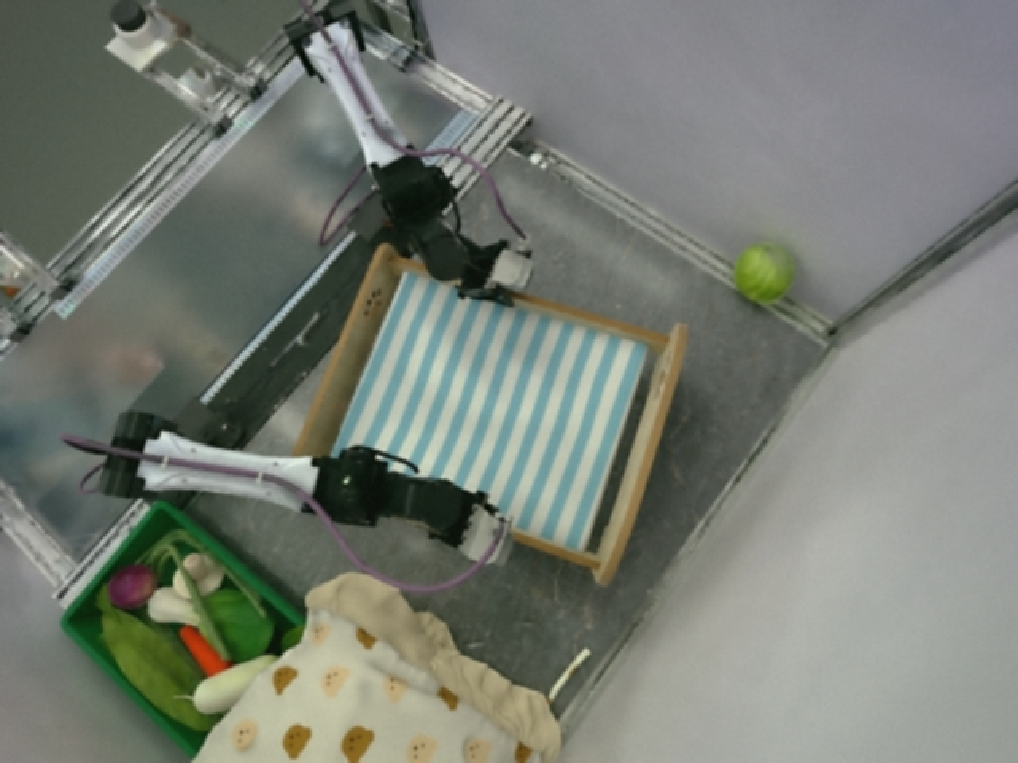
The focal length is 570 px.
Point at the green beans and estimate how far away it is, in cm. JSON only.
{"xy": [155, 557], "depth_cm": 94.6}
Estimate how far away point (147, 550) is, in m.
0.986
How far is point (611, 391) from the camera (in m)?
0.886
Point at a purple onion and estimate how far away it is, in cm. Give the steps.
Location: (135, 579)
Edge pixels: (132, 564), (132, 608)
Span in the image = 608 - 564 = 44 px
Actual span ≈ 6.8 cm
Distance from the camera = focal length × actual span / span in the image = 570 × 6.8 / 44 = 88.1 cm
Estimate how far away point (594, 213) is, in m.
1.090
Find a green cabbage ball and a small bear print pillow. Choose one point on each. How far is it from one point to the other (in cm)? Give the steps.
Green cabbage ball: at (764, 266), depth ≈ 94.4 cm
Small bear print pillow: at (441, 630), depth ≈ 91.2 cm
Offset in the image plane ≈ 79.2 cm
Depth offset = 94.4 - 91.2 = 3.2 cm
Distance = √(offset in the image plane² + depth offset²) = √(79.2² + 3.2²) = 79.3 cm
